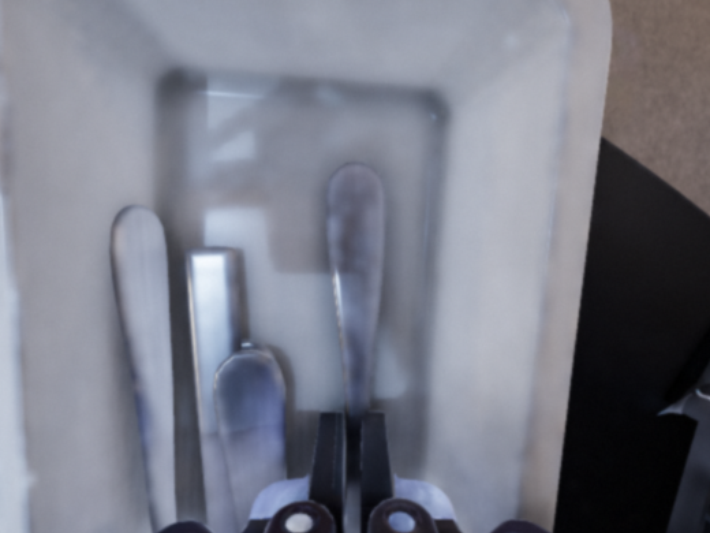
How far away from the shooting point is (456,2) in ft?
0.215

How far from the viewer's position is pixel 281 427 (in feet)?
0.332

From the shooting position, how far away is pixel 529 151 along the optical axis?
0.230ft

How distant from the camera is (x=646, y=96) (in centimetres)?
86.5

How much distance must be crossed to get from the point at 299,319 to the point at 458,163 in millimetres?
61

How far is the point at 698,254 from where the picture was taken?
4.71 inches

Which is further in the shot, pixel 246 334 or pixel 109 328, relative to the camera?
pixel 246 334

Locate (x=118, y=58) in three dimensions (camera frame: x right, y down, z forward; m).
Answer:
(-0.051, -0.044, 0.077)

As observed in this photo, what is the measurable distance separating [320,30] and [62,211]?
6.1 cm

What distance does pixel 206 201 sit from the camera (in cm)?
9.9

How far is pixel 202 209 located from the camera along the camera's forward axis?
100mm

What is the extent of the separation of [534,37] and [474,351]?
0.215 ft

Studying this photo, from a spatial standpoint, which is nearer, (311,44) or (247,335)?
(311,44)

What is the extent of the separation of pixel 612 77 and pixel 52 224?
3.642 ft

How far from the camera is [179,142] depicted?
0.318ft

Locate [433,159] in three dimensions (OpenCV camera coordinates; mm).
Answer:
(22, -30, 104)

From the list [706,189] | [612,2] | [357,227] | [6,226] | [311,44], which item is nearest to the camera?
[6,226]
